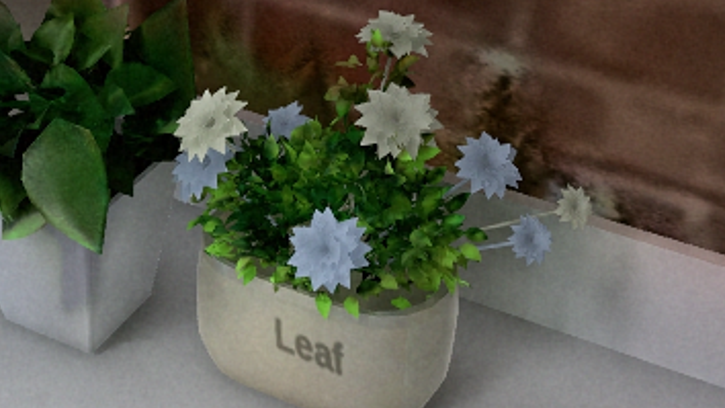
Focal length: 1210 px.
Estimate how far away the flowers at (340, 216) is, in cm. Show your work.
Physical span ≈ 17.0 cm
Opposite edges: (219, 90), (454, 335)
Apparent span = √((454 − 219)² + (335 − 90)²) = 339 px
Distance = focal length × physical span ÷ apparent span = 1210 × 17.0 ÷ 339 = 60.7 cm
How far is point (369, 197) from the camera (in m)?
0.576
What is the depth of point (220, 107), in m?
0.592
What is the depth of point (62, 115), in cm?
60.2
